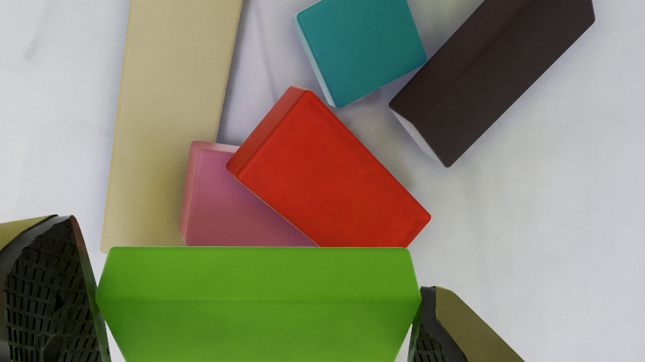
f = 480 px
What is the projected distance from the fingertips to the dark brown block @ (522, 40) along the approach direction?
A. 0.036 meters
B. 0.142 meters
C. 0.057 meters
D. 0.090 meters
C
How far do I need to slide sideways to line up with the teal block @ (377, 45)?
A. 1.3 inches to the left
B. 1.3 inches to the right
B
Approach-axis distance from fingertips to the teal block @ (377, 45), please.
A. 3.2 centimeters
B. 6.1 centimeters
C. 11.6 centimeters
B
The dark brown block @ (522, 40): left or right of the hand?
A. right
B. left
A
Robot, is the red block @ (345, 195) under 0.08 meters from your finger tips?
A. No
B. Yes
B
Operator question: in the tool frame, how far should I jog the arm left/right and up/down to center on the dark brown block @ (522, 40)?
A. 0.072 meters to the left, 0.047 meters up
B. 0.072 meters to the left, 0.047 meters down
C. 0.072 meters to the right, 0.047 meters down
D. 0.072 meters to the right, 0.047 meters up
D
